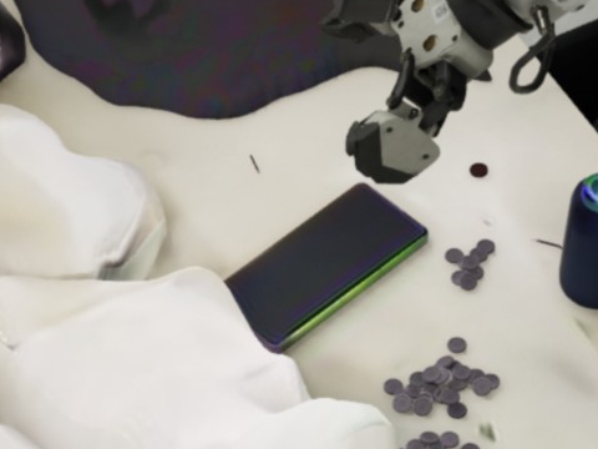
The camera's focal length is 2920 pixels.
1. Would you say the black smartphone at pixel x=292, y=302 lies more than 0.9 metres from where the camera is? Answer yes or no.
Yes
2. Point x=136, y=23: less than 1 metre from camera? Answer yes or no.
No
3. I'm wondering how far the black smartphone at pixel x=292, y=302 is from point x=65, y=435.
The distance is about 0.23 metres.
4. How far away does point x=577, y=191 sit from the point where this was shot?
Depth: 2.16 metres.
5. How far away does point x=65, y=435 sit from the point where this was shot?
2.06 metres or so.
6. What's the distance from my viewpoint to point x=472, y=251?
About 2.25 metres from the camera.
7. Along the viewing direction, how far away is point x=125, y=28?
Roughly 2.42 metres from the viewpoint.
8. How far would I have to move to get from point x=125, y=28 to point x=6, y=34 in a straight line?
Estimated: 0.10 metres.
